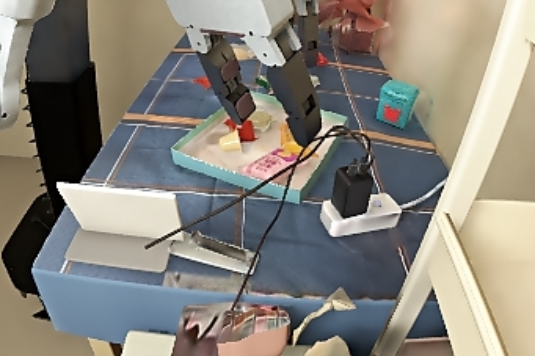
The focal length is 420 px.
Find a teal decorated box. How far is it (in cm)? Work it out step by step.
Pixel: (394, 94)
Endpoints: (388, 123), (404, 81)
Size in the image = √((404 - 388)² + (123 - 81)²) = 45 px
True size ≈ 10.2 cm
Depth = focal length · true size / size in the image = 420 · 10.2 / 45 = 95.2 cm
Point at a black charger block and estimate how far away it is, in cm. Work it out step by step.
Pixel: (352, 192)
Endpoints: (334, 185), (371, 190)
Size in the image = √((371 - 334)² + (190 - 185)²) = 37 px
True size ≈ 5.2 cm
Depth = focal length · true size / size in the image = 420 · 5.2 / 37 = 59.0 cm
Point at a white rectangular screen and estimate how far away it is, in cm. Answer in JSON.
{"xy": [110, 237], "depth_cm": 52.9}
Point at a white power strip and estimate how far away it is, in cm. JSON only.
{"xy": [383, 212], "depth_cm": 62.2}
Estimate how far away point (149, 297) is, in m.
0.492
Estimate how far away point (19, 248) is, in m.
1.069
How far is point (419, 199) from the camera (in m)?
0.695
